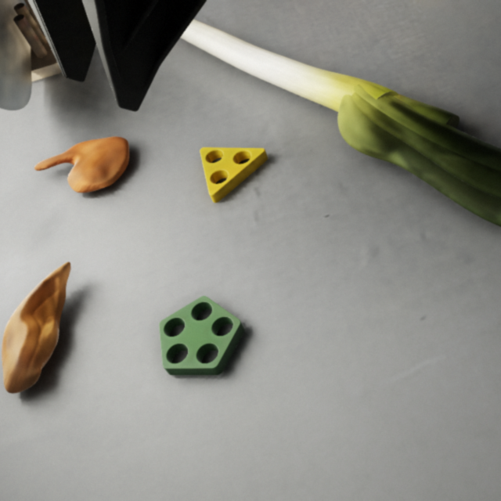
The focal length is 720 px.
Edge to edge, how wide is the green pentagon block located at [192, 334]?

4.9 cm

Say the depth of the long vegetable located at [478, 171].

43.3 cm

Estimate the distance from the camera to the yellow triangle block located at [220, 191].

48.5 cm

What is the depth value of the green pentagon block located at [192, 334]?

41.6 cm

